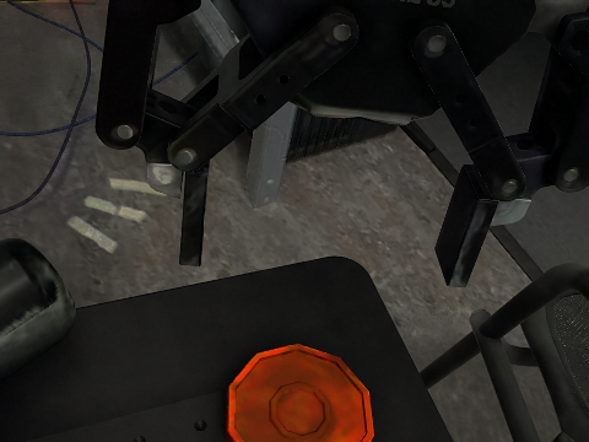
Pick the nearer of the dark grey office chair @ 566,350 and the spot at pixel 139,237.
A: the spot at pixel 139,237 B: the dark grey office chair @ 566,350
B: the dark grey office chair @ 566,350
Pick the nearer of the spot at pixel 486,404 and the spot at pixel 61,392.
A: the spot at pixel 486,404 B: the spot at pixel 61,392
B: the spot at pixel 61,392
Figure out the depth difference between the spot at pixel 192,28 and the closer spot at pixel 7,307
A: 72.4 centimetres B: 141.5 centimetres C: 37.1 centimetres D: 276.3 centimetres
B: 141.5 centimetres
30 centimetres — is the spot at pixel 552,37 closer than that to the camera?
A: Yes B: No
A: Yes
